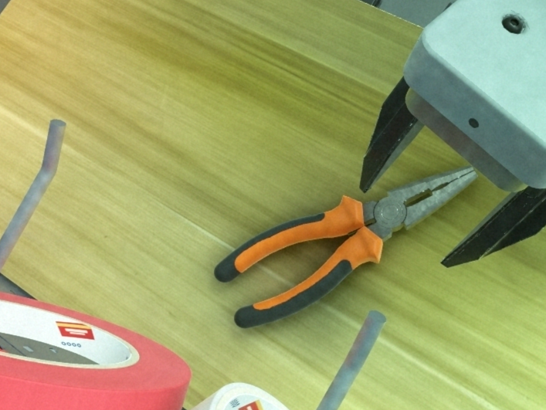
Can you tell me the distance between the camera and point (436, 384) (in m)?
0.359

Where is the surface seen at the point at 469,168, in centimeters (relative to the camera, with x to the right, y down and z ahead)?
(11.6, -2.1, 37.2)

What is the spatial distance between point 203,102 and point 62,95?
109 mm

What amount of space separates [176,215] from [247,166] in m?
0.057

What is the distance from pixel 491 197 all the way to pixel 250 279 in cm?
15.5

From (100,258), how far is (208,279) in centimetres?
7.7

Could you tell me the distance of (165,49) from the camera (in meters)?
0.455

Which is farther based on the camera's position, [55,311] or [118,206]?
[118,206]

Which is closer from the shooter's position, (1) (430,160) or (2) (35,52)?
(1) (430,160)

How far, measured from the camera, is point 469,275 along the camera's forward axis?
371mm

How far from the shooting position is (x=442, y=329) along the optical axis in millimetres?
366

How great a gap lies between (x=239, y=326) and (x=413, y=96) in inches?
9.23

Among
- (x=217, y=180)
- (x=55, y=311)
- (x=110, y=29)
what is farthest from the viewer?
(x=110, y=29)

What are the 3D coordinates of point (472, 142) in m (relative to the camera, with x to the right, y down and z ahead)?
(0.052, -0.016, 0.167)

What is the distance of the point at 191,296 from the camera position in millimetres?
401

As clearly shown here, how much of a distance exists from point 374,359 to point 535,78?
24.7 cm

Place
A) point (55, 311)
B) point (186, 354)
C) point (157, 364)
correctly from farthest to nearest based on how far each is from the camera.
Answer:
1. point (186, 354)
2. point (55, 311)
3. point (157, 364)

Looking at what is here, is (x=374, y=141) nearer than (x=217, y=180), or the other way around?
(x=374, y=141)

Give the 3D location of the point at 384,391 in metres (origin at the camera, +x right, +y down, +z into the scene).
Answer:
(0.064, 0.107, 0.363)

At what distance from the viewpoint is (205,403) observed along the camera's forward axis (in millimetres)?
171

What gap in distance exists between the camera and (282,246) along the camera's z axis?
38.5cm

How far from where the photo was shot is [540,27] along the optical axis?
0.160 metres

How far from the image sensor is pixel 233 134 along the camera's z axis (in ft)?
1.397
